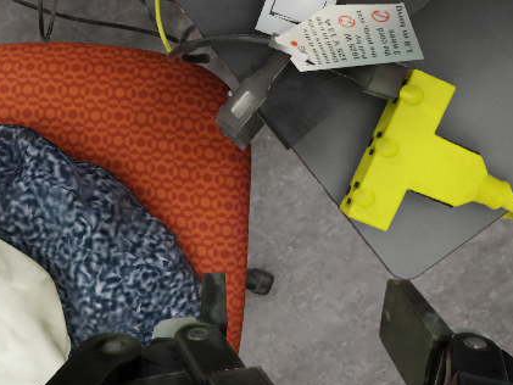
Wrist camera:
- the white warning tag @ (312, 43) horizontal offset from tool tip: right by 3.5 centimeters
- sideways alignment to the dark grey clamp @ (250, 93): left by 0.4 centimeters
- the yellow power strip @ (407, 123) approach-axis distance ahead of gripper: 20.8 centimeters
- remaining stroke from the jaw tips to the dark grey clamp @ (250, 93): 21.5 centimeters
